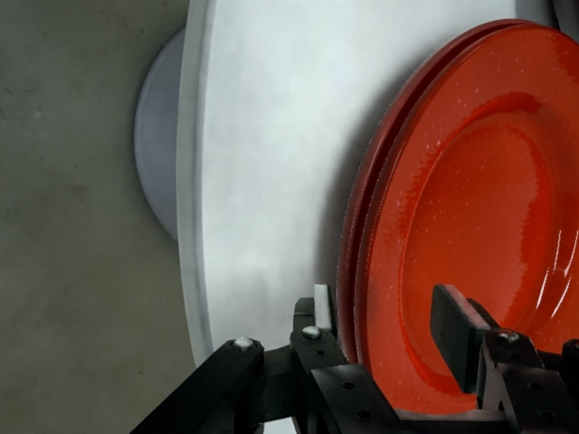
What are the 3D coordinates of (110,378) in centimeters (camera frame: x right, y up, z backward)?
(-36.9, -33.4, -91.7)

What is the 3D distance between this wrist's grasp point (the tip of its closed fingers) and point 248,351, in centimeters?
7.0

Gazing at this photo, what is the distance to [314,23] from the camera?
0.191 meters

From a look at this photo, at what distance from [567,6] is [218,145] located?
242mm

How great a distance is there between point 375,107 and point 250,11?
0.258 ft

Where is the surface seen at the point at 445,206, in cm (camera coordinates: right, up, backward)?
(8.8, 0.6, -24.3)

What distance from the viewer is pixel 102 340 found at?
89.5 centimetres

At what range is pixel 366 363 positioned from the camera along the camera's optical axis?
0.197 m

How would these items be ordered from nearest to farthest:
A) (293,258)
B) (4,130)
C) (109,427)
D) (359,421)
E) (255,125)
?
(359,421) → (255,125) → (293,258) → (4,130) → (109,427)

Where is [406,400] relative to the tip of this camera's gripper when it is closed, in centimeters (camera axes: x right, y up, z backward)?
(2.6, -6.0, -5.8)

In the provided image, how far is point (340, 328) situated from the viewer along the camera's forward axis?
20.5 cm

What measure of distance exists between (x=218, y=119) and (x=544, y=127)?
0.223 metres

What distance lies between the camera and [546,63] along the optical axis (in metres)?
0.242

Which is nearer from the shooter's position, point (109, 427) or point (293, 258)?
point (293, 258)

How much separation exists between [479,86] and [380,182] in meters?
0.080

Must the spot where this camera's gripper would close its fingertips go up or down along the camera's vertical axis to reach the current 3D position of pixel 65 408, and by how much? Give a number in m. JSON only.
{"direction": "down", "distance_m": 0.343}

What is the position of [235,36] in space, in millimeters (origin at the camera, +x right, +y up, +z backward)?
(-21, 71, -173)

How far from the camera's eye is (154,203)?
88.7 centimetres

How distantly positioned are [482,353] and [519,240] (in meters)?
0.198

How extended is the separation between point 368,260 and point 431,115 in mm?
72

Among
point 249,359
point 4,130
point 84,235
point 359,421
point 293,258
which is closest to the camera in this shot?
point 359,421

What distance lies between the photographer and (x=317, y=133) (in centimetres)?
20.2

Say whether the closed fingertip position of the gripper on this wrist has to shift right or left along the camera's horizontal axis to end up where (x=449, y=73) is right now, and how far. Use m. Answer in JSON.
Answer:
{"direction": "right", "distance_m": 0.037}

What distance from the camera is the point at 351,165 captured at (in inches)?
8.52

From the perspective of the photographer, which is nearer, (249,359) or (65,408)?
(249,359)

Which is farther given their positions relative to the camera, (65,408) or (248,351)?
(65,408)

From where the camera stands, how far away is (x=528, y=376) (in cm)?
9.3
